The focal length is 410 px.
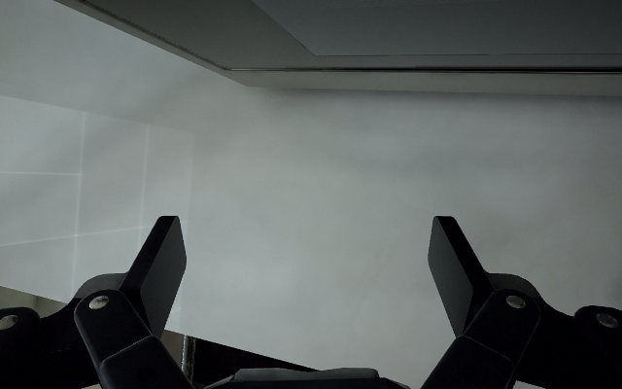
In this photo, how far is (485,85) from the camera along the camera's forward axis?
0.958 ft

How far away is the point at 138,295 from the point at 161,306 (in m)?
0.017

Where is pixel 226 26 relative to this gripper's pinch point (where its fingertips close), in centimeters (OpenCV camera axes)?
(-4.4, -9.9, 6.5)

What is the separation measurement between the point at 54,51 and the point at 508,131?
1.671ft

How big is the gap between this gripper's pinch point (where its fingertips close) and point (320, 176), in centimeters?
23.3

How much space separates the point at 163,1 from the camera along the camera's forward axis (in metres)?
0.194

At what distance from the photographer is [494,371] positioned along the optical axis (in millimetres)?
79

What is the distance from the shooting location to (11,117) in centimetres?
52.5

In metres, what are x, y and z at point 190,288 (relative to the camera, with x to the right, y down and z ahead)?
(-0.128, 0.099, 0.439)

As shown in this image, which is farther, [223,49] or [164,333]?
[164,333]

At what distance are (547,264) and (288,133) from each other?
0.247 metres

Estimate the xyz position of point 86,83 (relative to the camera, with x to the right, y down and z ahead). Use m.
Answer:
(-0.262, -0.129, 0.482)

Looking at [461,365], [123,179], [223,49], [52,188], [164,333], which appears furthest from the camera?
[164,333]

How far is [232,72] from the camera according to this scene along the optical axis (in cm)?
32.8

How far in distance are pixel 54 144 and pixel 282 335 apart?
357mm

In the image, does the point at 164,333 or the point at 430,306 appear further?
the point at 164,333

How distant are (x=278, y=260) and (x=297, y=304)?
46 millimetres

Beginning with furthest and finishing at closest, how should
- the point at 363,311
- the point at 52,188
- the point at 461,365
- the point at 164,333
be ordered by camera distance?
1. the point at 164,333
2. the point at 52,188
3. the point at 363,311
4. the point at 461,365

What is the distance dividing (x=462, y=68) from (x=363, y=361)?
0.262 meters

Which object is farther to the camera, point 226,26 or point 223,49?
point 223,49

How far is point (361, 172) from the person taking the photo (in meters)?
0.375

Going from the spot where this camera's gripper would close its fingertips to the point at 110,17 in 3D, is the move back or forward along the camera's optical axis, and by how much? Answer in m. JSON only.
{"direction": "forward", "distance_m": 0.062}

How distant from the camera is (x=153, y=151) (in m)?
0.452

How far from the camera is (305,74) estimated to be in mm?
311

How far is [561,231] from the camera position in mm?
322

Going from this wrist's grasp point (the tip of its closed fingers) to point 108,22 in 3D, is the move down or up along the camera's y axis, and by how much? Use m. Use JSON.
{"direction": "up", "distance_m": 0.104}

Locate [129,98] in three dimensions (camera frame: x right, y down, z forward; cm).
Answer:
(-20.2, -10.6, 46.1)
